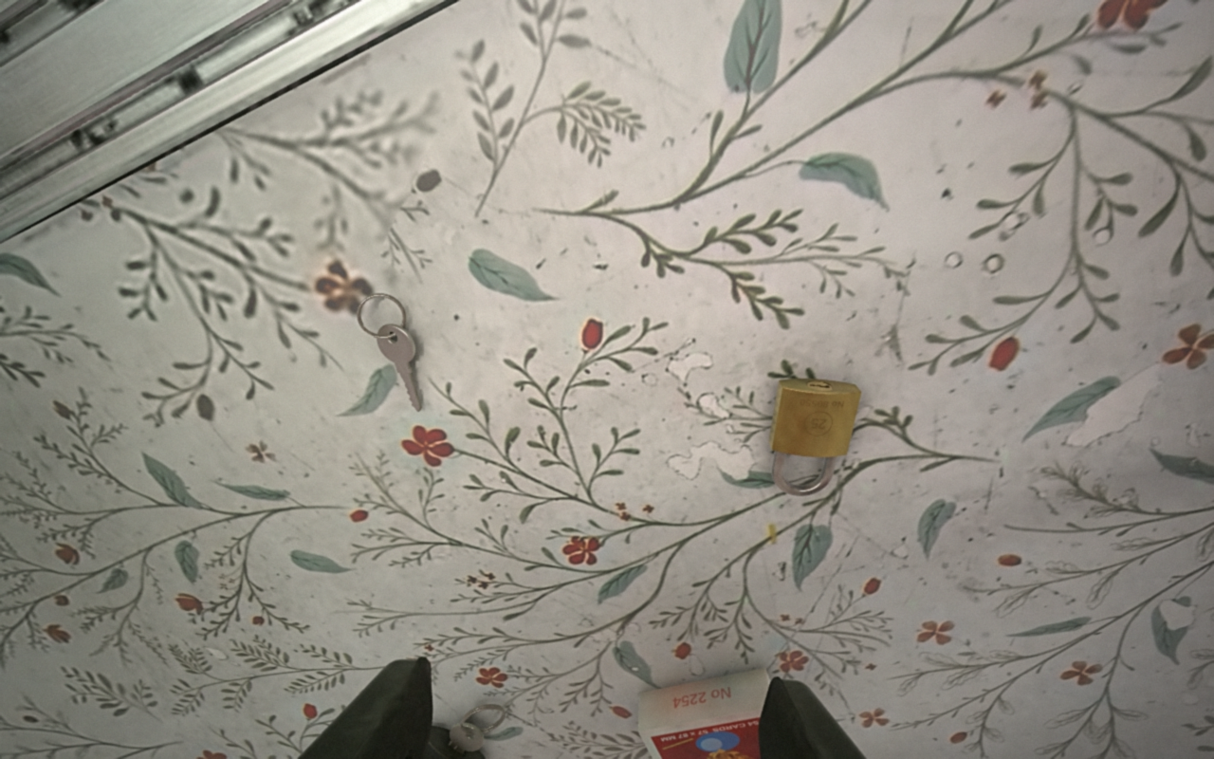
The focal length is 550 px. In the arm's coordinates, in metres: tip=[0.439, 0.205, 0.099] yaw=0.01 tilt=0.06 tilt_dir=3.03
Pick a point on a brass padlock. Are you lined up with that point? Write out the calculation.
Brass padlock: at (818, 402)
Spot straight below the gripper: (630, 404)
Gap right in the picture ~ 0.060 m
Gap up in the picture ~ 0.011 m
Picture right, in the arm's axes = (cos(yaw), sin(yaw)) = (cos(0.01), sin(0.01)) = (1.000, 0.010)
Picture up, in the arm's axes = (-sin(yaw), cos(yaw)) = (-0.010, 1.000)
Move = gap right * picture right + gap up * picture up = 0.060 * (1.000, 0.010) + 0.011 * (-0.010, 1.000) = (0.060, 0.012) m
New position = tip + move = (0.439, 0.205) + (0.060, 0.012) = (0.499, 0.217) m
Distance to move = sqrt(0.060**2 + 0.012**2) = 0.061 m
Lined up (within 0.02 m)? 0.061 >= 0.02, so no
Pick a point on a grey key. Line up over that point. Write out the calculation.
Grey key: at (398, 351)
Spot straight below the gripper: (630, 404)
Gap right in the picture ~ -0.081 m
Gap up in the picture ~ 0.016 m
Picture right, in the arm's axes = (cos(yaw), sin(yaw)) = (cos(0.01), sin(0.01)) = (1.000, 0.010)
Picture up, in the arm's axes = (-sin(yaw), cos(yaw)) = (-0.010, 1.000)
Move = gap right * picture right + gap up * picture up = -0.081 * (1.000, 0.010) + 0.016 * (-0.010, 1.000) = (-0.081, 0.015) m
New position = tip + move = (0.439, 0.205) + (-0.081, 0.015) = (0.358, 0.220) m
Distance to move = sqrt((-0.081)**2 + 0.015**2) = 0.082 m
Lined up before the move (within 0.02 m)? 0.082 >= 0.02, so no
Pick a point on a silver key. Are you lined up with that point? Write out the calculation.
Silver key: at (465, 733)
Spot straight below the gripper: (630, 404)
Gap right in the picture ~ -0.069 m
Gap up in the picture ~ -0.174 m
Picture right, in the arm's axes = (cos(yaw), sin(yaw)) = (cos(0.01), sin(0.01)) = (1.000, 0.010)
Picture up, in the arm's axes = (-sin(yaw), cos(yaw)) = (-0.010, 1.000)
Move = gap right * picture right + gap up * picture up = -0.069 * (1.000, 0.010) + (-0.174) * (-0.010, 1.000) = (-0.067, -0.175) m
New position = tip + move = (0.439, 0.205) + (-0.067, -0.175) = (0.372, 0.030) m
Distance to move = sqrt((-0.067)**2 + (-0.175)**2) = 0.187 m
Lined up (within 0.02 m)? 0.187 >= 0.02, so no
